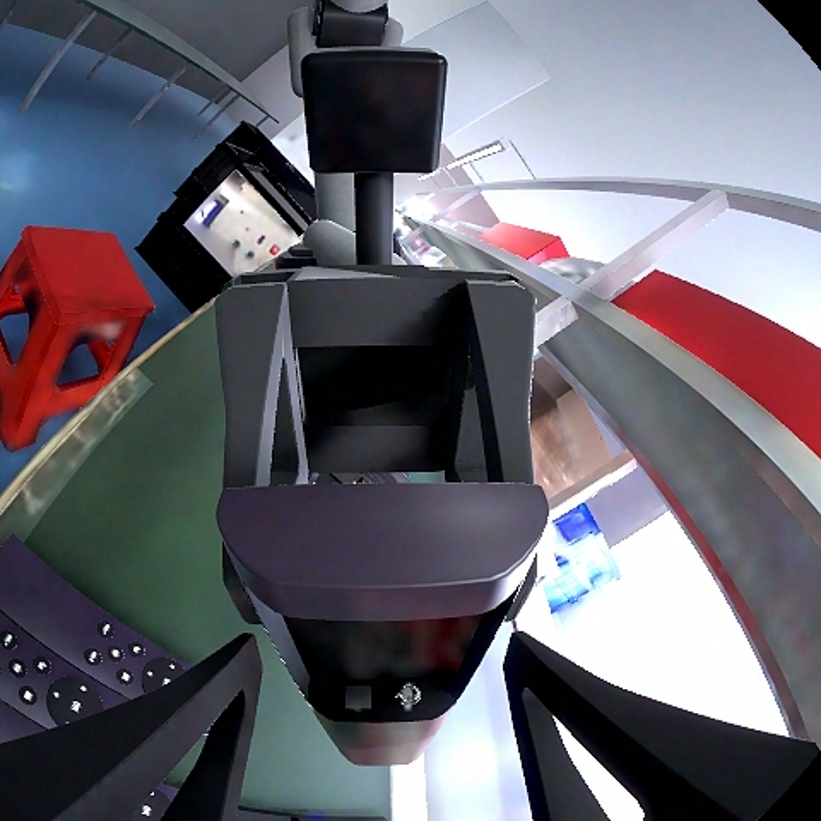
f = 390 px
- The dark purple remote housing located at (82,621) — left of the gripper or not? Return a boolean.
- True
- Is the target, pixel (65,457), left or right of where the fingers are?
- Left.
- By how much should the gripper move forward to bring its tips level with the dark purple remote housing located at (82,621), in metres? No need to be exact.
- 0.06 m.
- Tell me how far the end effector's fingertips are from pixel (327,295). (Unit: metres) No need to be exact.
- 0.10 m.
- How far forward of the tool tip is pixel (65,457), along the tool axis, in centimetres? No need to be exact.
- 13 cm.
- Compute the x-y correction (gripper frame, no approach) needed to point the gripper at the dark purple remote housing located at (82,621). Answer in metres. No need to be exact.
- Left: 0.17 m / down: 0.07 m.
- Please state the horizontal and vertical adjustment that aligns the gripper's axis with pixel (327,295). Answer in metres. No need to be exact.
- Left: 0.02 m / up: 0.09 m.
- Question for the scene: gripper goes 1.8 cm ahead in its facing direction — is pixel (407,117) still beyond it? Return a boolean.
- True
